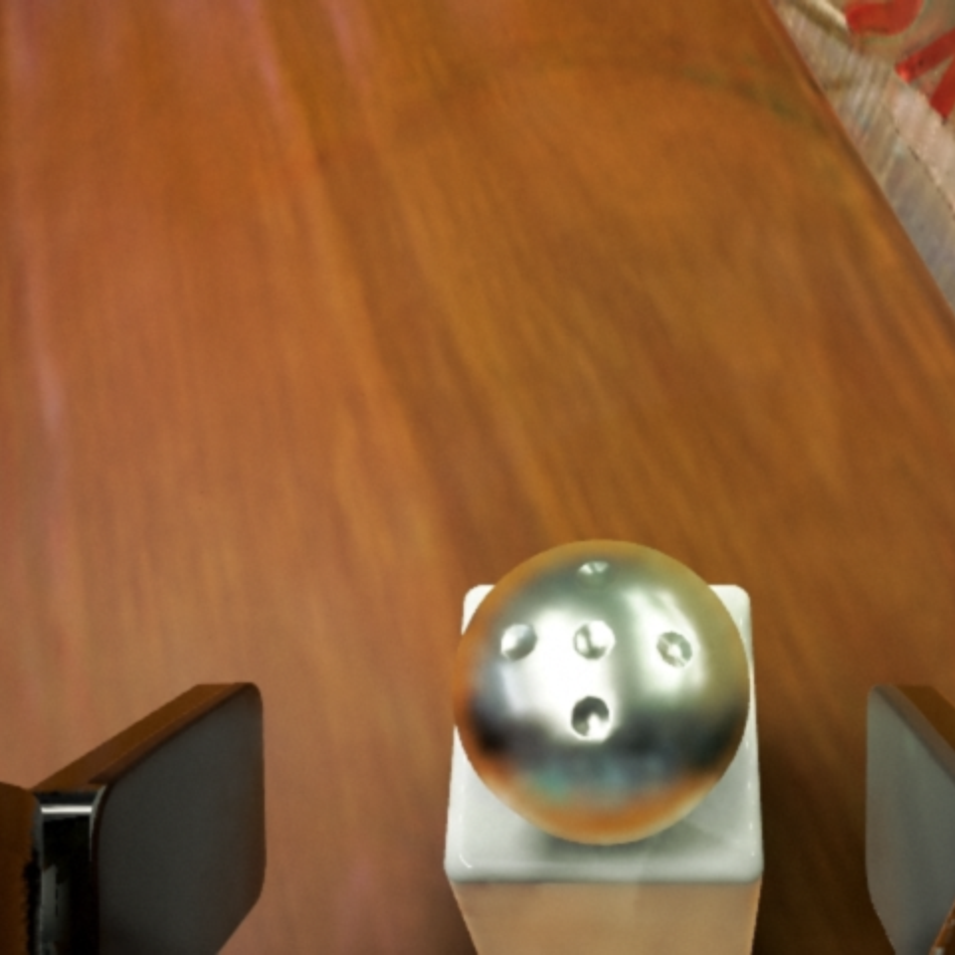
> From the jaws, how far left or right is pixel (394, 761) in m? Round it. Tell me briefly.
0.03 meters to the left, roughly.
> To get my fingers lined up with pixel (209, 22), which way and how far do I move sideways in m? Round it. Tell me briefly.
Just about 0.08 meters to the left.
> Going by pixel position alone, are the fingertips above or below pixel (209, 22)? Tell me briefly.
In the photo, the fingertips are below pixel (209, 22).
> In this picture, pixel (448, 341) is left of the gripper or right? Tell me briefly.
Should be left.
